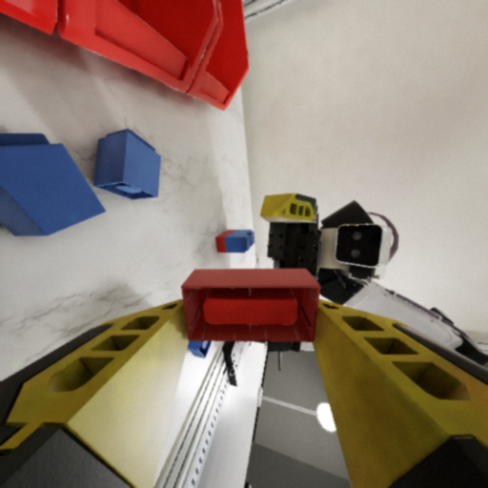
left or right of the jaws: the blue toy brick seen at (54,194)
My answer: left.
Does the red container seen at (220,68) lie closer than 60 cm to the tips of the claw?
Yes.
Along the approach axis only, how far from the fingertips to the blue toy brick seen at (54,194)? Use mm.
10 mm more.
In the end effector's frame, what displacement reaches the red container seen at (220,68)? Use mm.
Move 46 mm left, 213 mm up and 266 mm forward.
